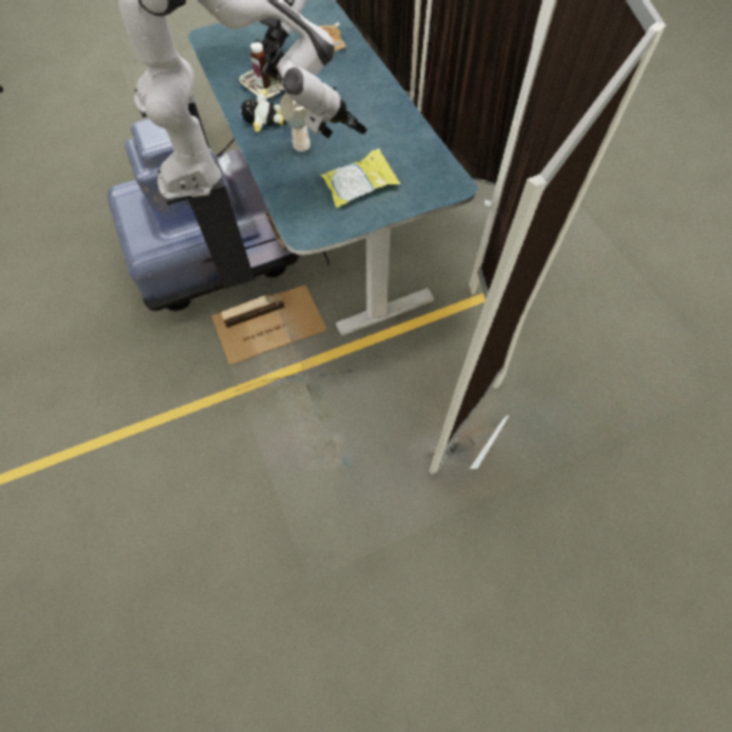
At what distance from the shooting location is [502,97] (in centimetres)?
218.6

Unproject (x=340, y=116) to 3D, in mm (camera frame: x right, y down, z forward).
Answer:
(-77, -768, 1602)

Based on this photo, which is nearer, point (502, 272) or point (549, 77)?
point (502, 272)

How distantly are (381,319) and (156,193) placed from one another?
1.076m

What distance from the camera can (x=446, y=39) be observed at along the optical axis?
208.1 cm

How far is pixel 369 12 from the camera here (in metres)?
2.680

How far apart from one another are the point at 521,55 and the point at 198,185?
1327 millimetres

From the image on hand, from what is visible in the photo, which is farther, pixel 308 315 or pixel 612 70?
pixel 308 315

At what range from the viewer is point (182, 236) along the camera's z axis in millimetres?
2223

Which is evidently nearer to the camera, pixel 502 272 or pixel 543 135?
pixel 502 272

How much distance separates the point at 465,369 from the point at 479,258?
3.714 ft

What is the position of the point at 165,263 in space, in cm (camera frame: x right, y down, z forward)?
(-83.9, -42.7, 217.2)

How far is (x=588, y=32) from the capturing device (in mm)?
1233

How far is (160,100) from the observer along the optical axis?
150.4 cm

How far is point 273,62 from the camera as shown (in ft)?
6.630

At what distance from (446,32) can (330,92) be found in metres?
0.857

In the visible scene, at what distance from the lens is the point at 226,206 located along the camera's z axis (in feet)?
6.410
